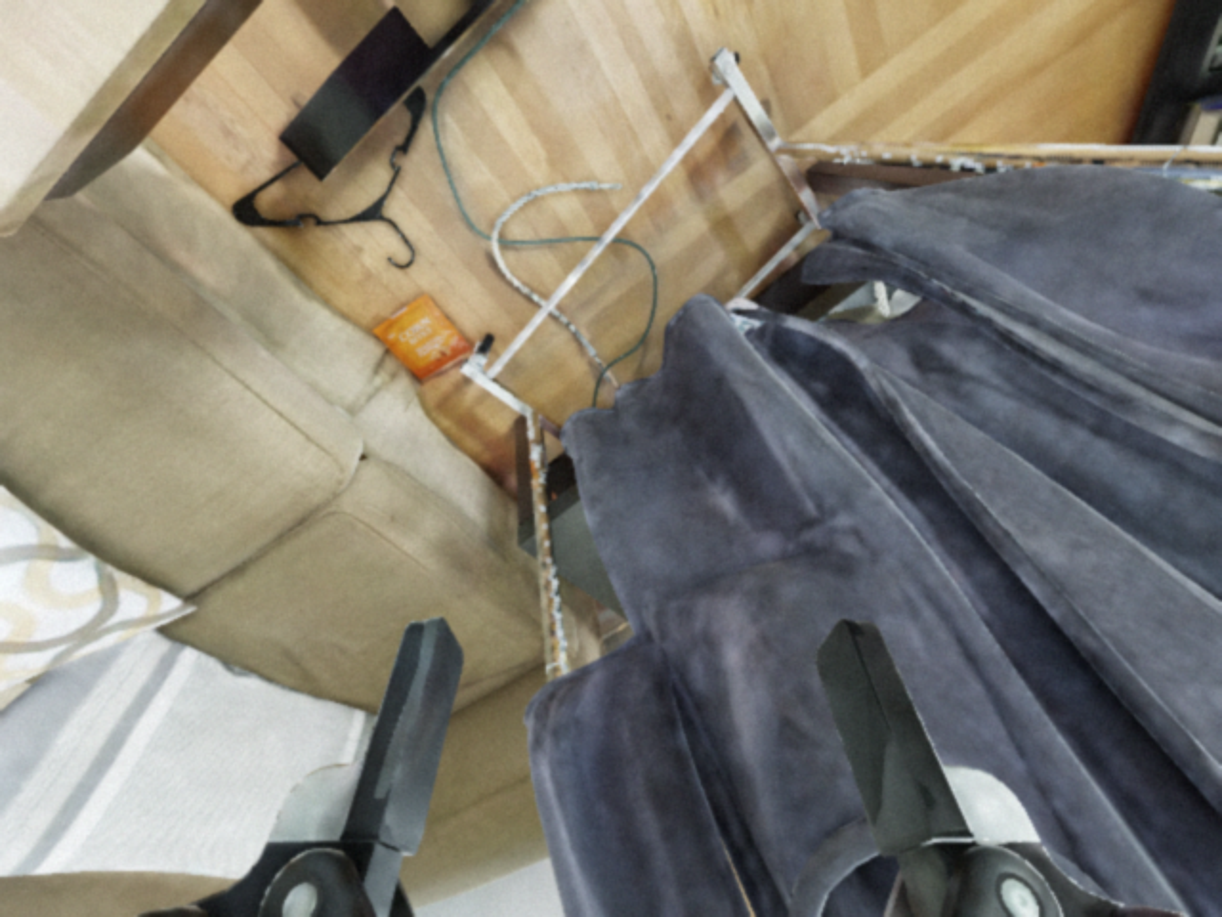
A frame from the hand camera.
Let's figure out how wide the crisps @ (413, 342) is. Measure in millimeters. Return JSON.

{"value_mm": 140}

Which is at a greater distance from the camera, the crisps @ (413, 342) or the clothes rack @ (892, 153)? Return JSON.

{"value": "crisps"}

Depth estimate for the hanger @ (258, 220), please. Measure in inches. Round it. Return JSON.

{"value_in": 34}

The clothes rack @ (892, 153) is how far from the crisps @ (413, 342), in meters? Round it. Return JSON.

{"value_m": 0.89}

